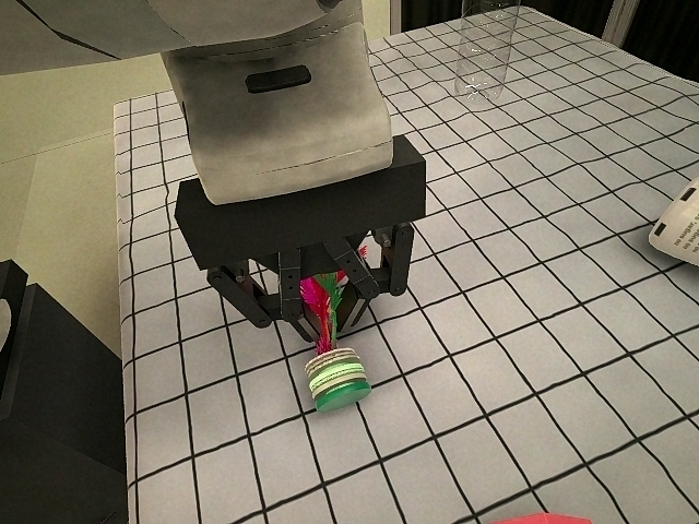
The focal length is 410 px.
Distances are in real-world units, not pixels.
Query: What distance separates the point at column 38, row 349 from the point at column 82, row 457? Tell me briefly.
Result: About 0.110 m.
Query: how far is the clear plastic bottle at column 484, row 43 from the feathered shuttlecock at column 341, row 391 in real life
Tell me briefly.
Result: It comes to 0.425 m.
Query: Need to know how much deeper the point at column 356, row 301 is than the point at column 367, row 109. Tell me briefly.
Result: by 0.153 m
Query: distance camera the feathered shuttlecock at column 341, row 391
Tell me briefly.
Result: About 0.252 m from the camera.
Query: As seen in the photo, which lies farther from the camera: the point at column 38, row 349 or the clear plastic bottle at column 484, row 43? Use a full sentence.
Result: The clear plastic bottle at column 484, row 43 sits farther back.
